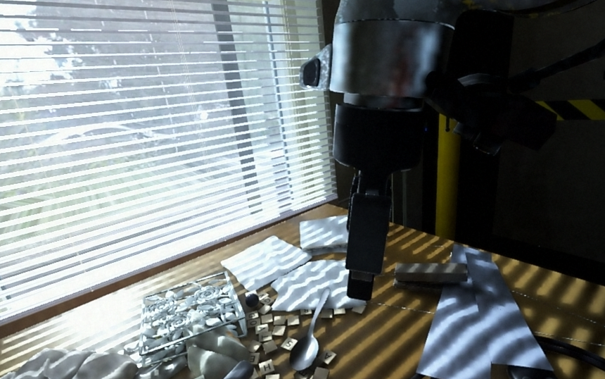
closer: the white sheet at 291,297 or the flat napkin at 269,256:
The white sheet
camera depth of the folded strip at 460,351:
387 mm
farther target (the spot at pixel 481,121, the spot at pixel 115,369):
The spot at pixel 115,369
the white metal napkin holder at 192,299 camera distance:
522 mm
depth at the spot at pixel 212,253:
768 mm
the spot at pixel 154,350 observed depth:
422 mm
